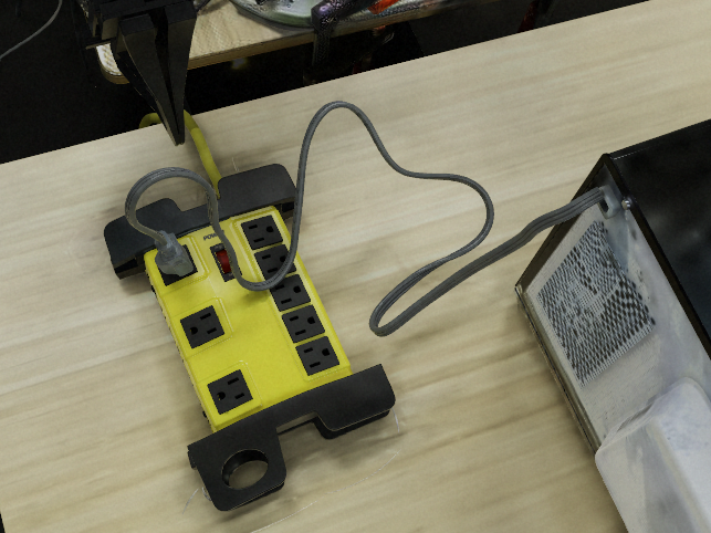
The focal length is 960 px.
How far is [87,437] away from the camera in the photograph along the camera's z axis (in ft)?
2.483

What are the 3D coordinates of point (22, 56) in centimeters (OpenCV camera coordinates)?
(-62.9, -39.6, 185.0)

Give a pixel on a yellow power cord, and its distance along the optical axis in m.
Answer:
(198, 134), 0.851 m

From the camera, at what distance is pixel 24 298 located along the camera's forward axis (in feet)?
2.606

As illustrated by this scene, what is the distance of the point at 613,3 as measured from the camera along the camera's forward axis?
2.046 meters

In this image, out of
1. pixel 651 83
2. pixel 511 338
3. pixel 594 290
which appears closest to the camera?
pixel 594 290

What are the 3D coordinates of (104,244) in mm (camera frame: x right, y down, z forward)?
(-211, -18, 818)

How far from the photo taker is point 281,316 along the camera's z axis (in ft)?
2.493

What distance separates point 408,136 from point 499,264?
0.485 ft

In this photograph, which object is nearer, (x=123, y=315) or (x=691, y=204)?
(x=691, y=204)

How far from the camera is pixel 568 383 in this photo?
77.4cm

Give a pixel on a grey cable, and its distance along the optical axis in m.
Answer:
(554,215), 0.619 m

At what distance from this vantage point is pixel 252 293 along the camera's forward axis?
76.7 cm

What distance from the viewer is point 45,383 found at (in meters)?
0.770

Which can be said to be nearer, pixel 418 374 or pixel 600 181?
pixel 600 181

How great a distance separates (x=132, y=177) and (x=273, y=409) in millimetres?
255

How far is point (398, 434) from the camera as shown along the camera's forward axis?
0.781 m

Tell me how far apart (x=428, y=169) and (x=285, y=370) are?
0.245m

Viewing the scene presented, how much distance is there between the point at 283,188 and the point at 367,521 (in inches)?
11.04
